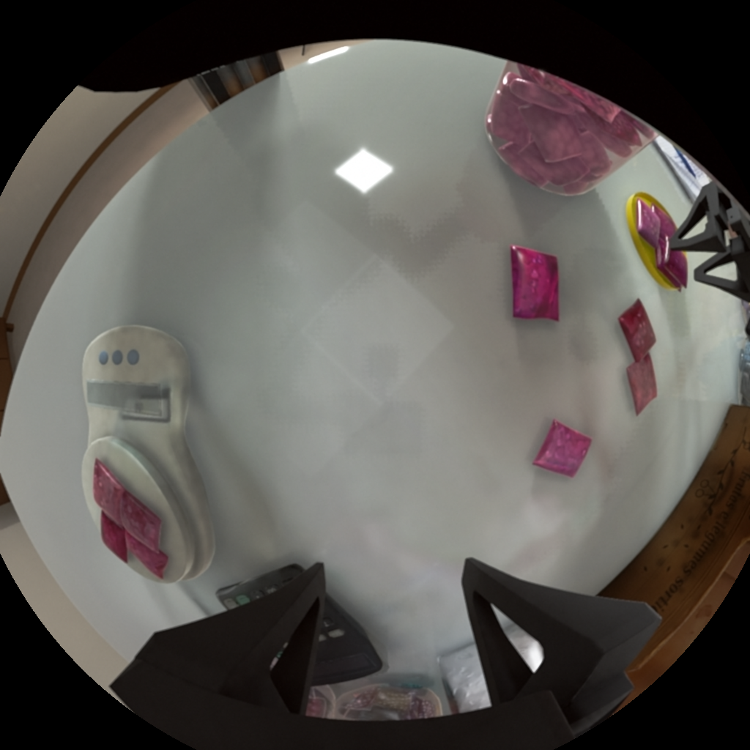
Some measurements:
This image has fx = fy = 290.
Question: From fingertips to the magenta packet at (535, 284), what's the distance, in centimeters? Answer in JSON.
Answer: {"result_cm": 19.3}

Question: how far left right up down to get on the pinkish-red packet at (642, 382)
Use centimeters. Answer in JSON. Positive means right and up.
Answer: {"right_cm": 22.7, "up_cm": 7.0}

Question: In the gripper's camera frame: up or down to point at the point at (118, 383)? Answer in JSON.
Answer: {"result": "up"}

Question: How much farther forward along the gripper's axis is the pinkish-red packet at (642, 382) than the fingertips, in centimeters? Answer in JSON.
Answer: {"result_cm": 8.2}

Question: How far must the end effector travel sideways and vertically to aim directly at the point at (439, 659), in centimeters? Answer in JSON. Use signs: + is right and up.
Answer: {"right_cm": 6.1, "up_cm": -22.5}

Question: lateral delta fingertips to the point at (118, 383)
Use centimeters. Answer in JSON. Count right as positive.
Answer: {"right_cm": -21.3}

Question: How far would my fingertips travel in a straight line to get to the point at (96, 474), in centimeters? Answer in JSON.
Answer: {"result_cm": 23.5}

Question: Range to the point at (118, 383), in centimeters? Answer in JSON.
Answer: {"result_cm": 16.4}

